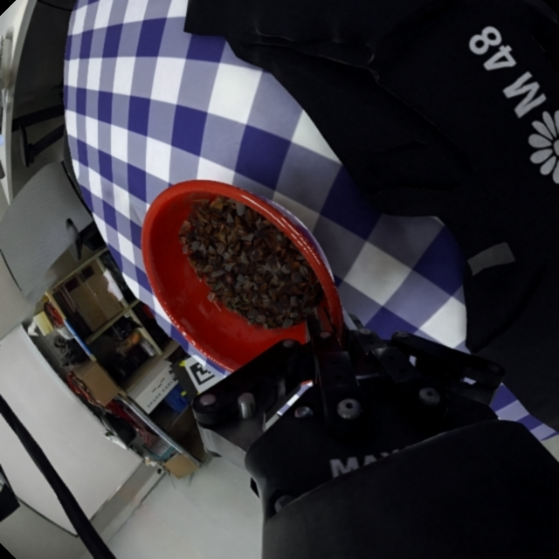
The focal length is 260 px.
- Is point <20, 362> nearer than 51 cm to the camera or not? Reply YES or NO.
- NO.
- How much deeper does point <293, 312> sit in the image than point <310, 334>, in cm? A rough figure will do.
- 5 cm.
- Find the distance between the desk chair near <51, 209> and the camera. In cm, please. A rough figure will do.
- 87 cm.
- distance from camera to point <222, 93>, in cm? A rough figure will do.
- 17 cm.
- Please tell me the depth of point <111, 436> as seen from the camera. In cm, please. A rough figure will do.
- 116 cm.
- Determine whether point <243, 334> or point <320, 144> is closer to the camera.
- Point <320, 144>.
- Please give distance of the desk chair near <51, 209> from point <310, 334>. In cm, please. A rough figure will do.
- 135 cm.
